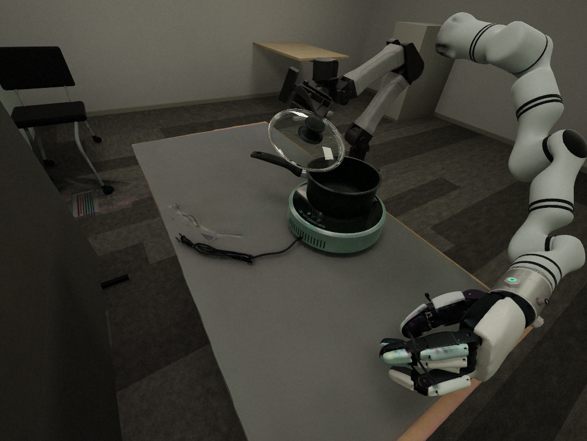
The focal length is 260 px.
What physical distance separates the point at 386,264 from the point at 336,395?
325mm

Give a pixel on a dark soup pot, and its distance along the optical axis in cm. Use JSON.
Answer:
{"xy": [340, 196], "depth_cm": 60.6}

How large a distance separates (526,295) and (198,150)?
1045 millimetres

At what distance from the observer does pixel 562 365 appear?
4.150 feet

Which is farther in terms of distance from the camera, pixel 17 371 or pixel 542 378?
pixel 542 378

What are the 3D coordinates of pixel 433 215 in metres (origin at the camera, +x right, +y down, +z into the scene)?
(1.118, -0.039, 2.109)

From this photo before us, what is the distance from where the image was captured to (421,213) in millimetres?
2116

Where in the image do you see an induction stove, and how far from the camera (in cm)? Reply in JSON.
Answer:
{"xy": [329, 240], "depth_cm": 62.0}

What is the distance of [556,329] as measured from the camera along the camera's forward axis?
4.617 feet

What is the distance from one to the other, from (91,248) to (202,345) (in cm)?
87.2

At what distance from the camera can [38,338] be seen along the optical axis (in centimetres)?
67.6

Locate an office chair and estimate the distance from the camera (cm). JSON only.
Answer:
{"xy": [107, 191], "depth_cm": 201.4}

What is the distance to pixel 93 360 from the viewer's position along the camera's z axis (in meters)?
0.964

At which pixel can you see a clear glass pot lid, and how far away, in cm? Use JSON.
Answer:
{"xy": [312, 141], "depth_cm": 60.5}

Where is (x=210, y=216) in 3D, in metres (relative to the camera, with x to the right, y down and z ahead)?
(-0.235, -0.010, 0.745)

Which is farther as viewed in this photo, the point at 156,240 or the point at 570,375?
the point at 156,240

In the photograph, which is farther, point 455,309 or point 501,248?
point 501,248

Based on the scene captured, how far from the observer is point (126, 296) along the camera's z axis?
139.3 cm

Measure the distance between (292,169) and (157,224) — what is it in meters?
1.488

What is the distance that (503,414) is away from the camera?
1094 mm

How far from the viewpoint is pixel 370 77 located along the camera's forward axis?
0.810m
